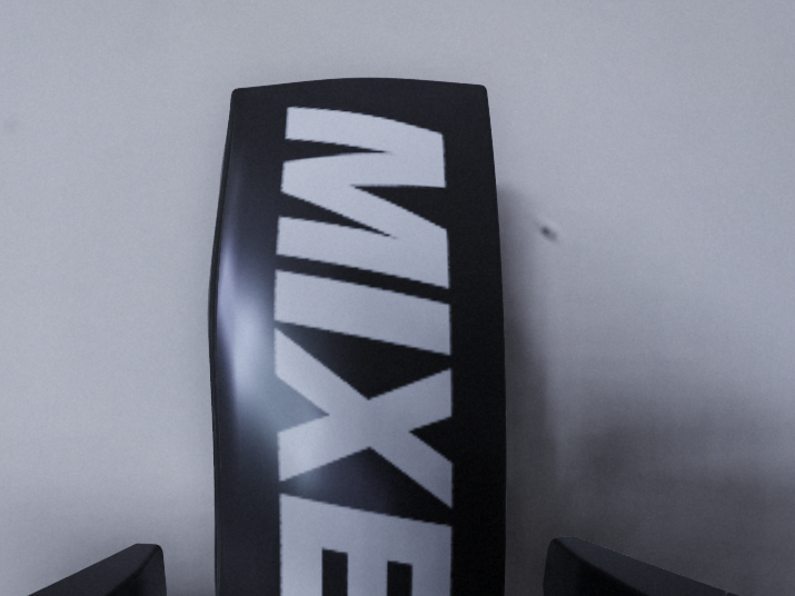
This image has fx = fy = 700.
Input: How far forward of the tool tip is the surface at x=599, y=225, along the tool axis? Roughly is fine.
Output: Approx. 0.04 metres
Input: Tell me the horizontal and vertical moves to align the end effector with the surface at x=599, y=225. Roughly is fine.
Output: 0.05 metres right and 0.06 metres up
